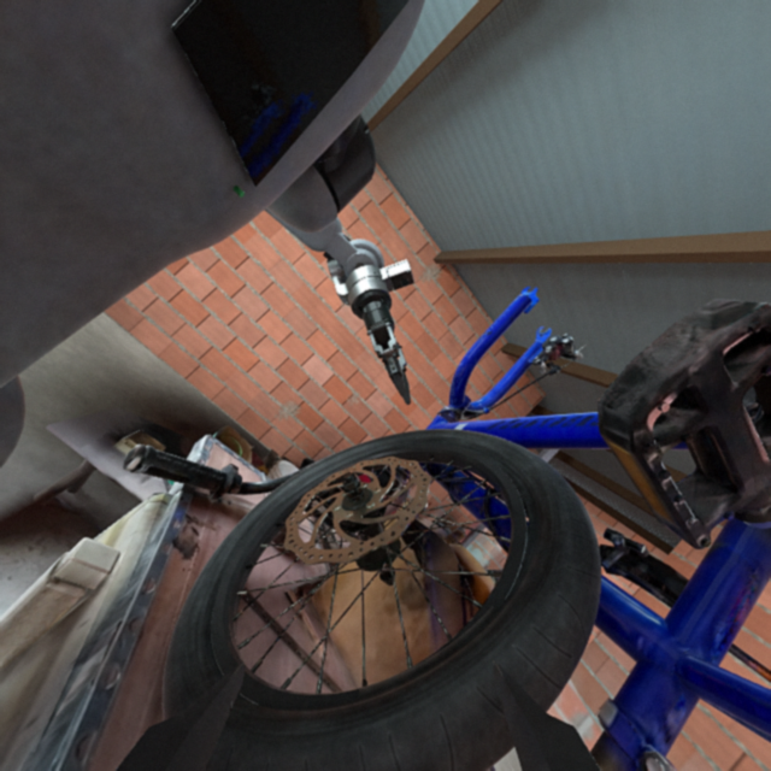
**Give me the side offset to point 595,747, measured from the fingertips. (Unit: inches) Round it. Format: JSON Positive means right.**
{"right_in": 5}

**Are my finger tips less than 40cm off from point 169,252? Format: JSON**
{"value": true}

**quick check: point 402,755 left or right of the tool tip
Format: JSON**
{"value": "right"}

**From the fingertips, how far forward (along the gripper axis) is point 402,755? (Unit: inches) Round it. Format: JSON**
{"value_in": 1}

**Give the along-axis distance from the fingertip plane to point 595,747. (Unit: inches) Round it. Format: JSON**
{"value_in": 3}

